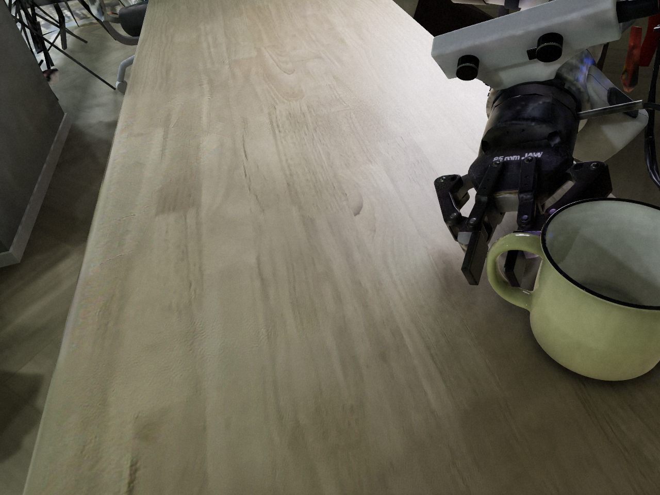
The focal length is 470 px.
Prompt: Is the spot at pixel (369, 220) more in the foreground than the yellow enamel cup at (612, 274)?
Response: nope

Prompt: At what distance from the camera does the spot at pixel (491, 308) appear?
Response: about 36.9 cm

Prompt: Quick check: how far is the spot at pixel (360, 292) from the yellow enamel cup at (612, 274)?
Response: about 18.9 cm

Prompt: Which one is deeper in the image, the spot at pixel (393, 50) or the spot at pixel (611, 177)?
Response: the spot at pixel (611, 177)

